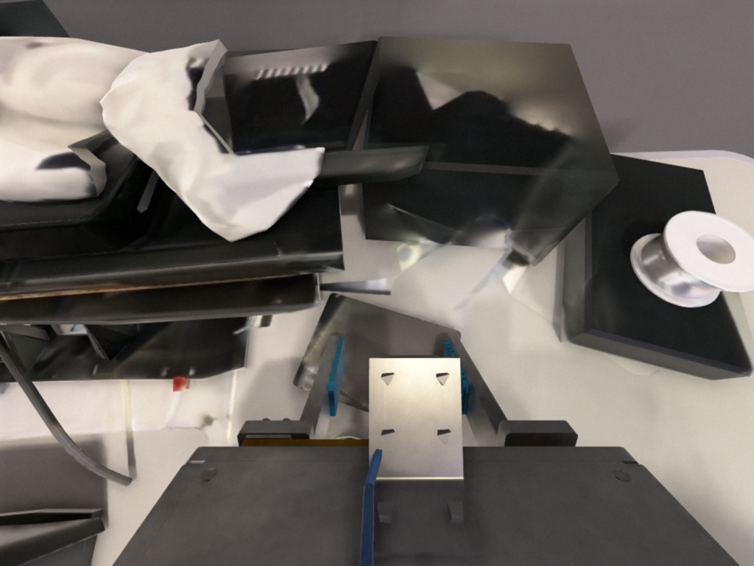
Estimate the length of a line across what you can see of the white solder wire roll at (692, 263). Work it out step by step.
True size ≈ 6.4 cm
Edges: (692, 210), (692, 307)
Apparent size = 307 - 210 = 97 px
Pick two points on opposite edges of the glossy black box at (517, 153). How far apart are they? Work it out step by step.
True size ≈ 15.0 cm
Edges: (363, 147), (611, 157)
Apparent size = √((611 - 363)² + (157 - 147)²) = 248 px
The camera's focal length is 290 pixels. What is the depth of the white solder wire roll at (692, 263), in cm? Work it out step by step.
Depth = focal length · true size / apparent size = 290 · 6.4 / 97 = 19.1 cm
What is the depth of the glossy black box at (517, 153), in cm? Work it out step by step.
Depth = focal length · true size / apparent size = 290 · 15.0 / 248 = 17.5 cm
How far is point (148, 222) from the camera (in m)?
0.15
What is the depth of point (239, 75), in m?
0.18
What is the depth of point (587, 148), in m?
0.18
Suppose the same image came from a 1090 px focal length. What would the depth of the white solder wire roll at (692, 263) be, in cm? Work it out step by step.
Depth = focal length · true size / apparent size = 1090 · 6.4 / 97 = 71.9 cm
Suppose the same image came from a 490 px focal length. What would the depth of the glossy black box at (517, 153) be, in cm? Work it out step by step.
Depth = focal length · true size / apparent size = 490 · 15.0 / 248 = 29.6 cm
